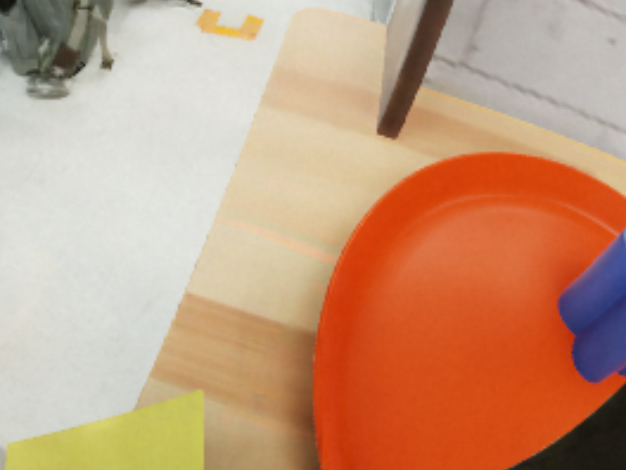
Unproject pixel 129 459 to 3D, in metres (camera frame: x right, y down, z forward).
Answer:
(-0.031, 0.042, 0.090)

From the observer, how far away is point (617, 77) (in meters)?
0.227

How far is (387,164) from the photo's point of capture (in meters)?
0.210

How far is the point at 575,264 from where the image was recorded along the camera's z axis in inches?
7.80

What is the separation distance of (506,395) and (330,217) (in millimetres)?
83

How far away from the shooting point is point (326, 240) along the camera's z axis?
0.182 m

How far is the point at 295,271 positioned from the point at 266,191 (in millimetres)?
33

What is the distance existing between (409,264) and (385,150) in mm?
56

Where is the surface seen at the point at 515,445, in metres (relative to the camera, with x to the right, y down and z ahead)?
(0.064, 0.061, 0.150)

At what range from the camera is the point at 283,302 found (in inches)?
6.46

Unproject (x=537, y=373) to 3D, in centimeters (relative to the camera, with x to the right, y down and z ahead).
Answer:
(7.5, 4.4, 16.6)

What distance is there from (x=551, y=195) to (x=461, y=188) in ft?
0.150

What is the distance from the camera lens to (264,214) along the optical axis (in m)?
0.182

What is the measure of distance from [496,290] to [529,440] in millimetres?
51

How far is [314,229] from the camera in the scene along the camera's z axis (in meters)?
0.183

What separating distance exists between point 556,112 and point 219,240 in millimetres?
178

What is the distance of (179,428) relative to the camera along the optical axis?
9.5 cm

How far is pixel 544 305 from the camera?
183 mm
